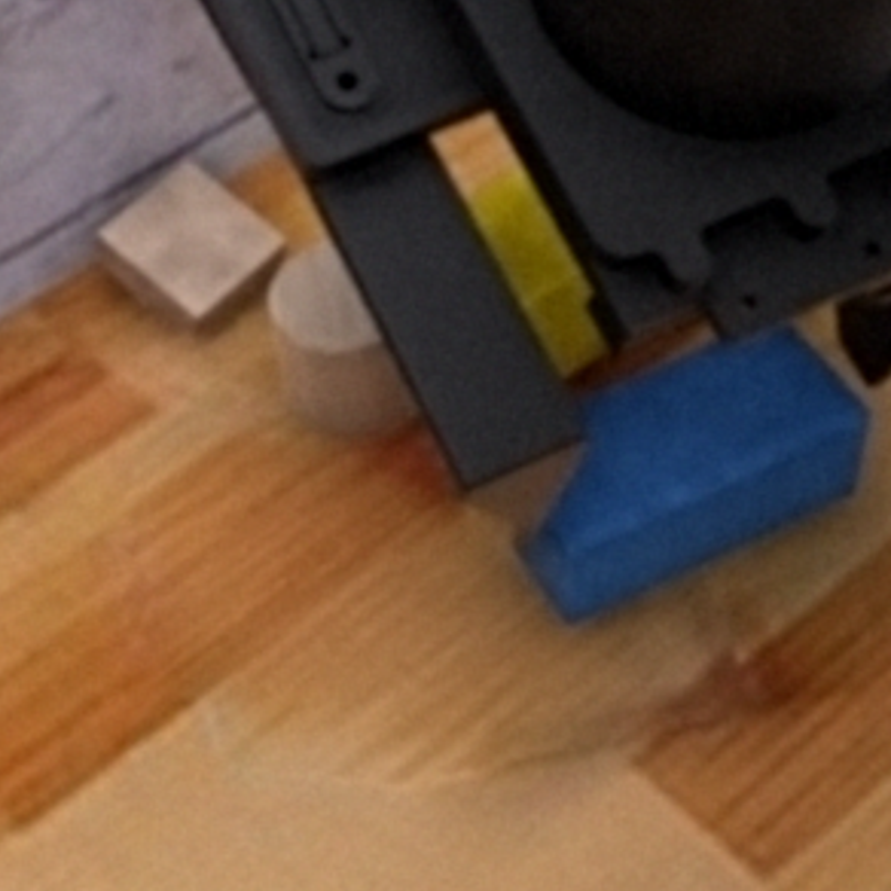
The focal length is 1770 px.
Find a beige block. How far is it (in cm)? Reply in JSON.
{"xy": [199, 248], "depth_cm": 39.3}
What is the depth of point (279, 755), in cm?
32.4
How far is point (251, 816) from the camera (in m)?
0.316
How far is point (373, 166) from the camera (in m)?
0.266
